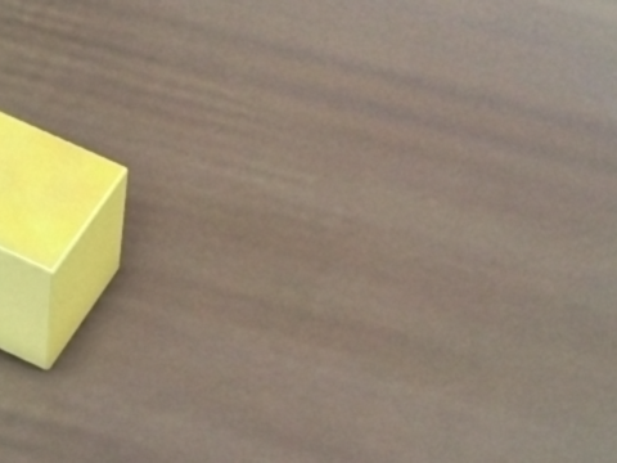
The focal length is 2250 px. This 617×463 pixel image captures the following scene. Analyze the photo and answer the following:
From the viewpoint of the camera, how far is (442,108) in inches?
18.83

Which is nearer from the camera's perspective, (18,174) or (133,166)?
(18,174)

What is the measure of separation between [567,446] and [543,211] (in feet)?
0.189

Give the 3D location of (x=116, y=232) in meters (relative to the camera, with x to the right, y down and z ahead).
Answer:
(-0.036, 0.000, 0.427)

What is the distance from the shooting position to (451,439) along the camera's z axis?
1.395 ft

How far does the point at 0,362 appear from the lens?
42.4cm

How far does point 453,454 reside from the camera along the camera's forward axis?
1.388 feet

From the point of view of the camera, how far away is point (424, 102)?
1.571 ft

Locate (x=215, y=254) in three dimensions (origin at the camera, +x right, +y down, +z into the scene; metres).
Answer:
(-0.018, 0.004, 0.446)

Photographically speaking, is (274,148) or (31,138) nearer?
(31,138)

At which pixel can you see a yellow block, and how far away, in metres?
[8,242], 0.402 metres

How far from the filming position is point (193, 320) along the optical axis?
0.435 meters

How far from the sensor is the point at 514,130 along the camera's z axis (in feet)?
1.564

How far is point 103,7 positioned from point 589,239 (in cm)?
11.6

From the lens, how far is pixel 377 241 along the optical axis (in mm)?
453

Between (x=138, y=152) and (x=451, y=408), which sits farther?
(x=138, y=152)

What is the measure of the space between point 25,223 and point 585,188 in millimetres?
126

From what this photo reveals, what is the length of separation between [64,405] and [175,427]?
0.021m
